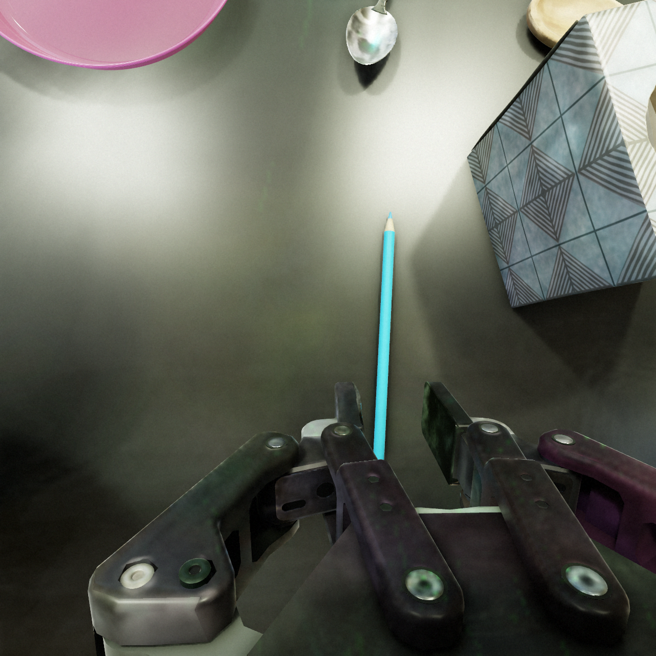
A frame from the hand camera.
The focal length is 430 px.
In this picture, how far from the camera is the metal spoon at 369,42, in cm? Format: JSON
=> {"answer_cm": 30}
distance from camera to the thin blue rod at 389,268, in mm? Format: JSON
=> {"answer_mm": 289}
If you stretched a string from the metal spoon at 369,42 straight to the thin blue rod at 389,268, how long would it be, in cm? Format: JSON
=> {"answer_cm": 16}
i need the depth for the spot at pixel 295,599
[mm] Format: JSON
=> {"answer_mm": 71}
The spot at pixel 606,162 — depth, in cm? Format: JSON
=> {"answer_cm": 18}
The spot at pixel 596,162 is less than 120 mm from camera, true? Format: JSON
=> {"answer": false}
